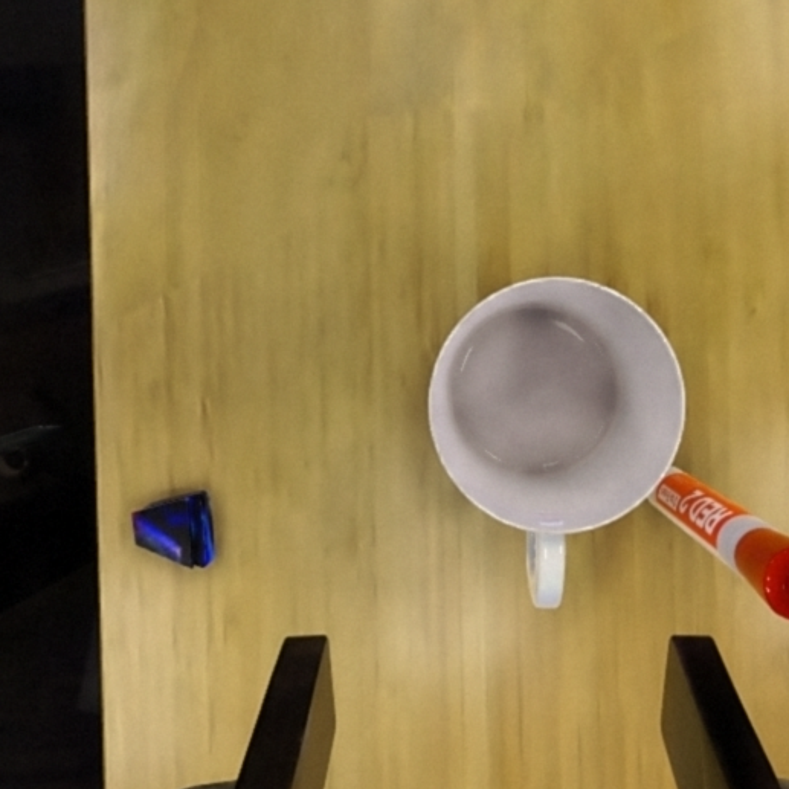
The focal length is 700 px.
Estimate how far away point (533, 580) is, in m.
0.219
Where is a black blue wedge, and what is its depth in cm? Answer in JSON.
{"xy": [190, 525], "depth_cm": 27.0}
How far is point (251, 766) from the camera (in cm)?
9.5
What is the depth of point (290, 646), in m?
0.116
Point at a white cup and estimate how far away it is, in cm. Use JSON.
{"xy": [544, 450], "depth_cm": 27.0}
